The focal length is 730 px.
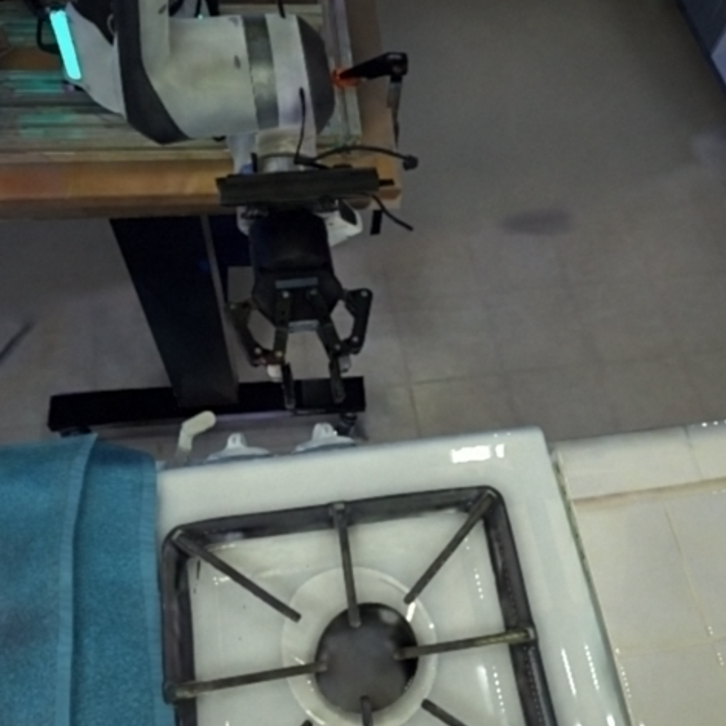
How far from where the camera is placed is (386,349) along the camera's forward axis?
5.534 feet

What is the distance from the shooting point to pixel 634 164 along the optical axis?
202.3 centimetres

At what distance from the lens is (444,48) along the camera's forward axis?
2.20m

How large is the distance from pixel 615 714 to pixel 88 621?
1.232 ft

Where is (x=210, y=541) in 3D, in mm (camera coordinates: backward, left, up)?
(-546, 112, -132)

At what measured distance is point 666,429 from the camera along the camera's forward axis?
1.977ft

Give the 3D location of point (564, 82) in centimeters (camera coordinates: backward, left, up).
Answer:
(-216.7, -60.8, 84.0)

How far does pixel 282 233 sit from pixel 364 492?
24.6 cm

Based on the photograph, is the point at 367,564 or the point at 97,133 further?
the point at 97,133

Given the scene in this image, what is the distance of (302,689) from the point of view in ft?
1.69

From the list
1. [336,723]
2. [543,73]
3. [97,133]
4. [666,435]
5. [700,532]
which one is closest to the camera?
[336,723]

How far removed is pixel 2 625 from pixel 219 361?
2.567 ft

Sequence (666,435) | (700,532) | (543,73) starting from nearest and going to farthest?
(700,532), (666,435), (543,73)

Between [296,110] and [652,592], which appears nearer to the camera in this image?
[652,592]

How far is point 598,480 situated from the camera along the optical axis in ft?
1.90

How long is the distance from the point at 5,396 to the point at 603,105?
1.77 metres

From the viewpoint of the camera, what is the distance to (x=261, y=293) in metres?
0.67

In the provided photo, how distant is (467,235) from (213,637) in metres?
1.48

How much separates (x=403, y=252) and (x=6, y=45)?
3.387 feet

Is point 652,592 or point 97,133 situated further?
point 97,133

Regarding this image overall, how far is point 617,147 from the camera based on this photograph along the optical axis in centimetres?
205.1

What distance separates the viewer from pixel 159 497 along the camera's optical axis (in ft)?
1.85

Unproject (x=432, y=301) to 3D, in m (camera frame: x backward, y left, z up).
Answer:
(-1.758, -0.170, 0.149)
